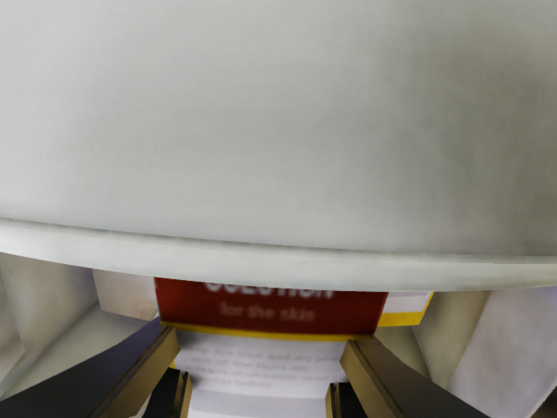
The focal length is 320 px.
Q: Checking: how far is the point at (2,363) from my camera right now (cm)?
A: About 9.8 centimetres
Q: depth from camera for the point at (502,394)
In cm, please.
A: About 8.2 centimetres
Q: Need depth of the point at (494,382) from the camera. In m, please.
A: About 0.088 metres
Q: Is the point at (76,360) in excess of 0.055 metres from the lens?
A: Yep
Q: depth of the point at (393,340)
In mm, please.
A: About 166 millimetres
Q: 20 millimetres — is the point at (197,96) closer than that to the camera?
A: Nope
